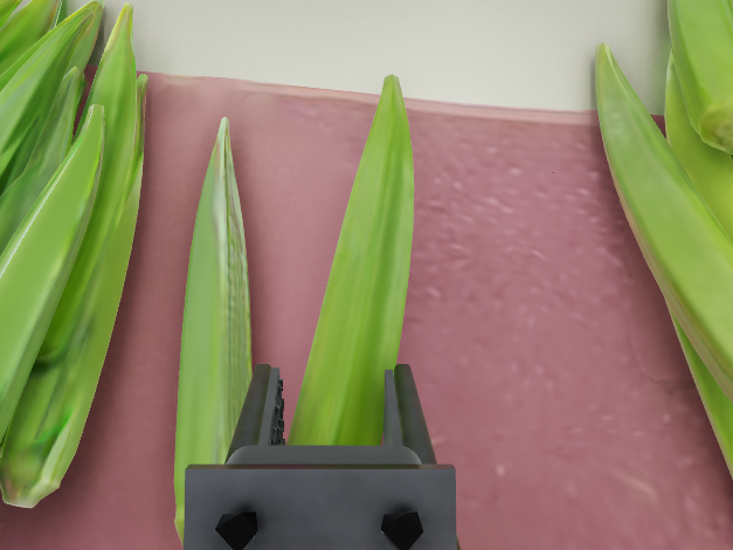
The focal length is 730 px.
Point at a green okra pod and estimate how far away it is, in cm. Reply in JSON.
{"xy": [379, 190], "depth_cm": 20.9}
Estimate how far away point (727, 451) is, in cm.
21.1
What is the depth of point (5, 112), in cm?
22.4
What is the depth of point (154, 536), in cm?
22.4
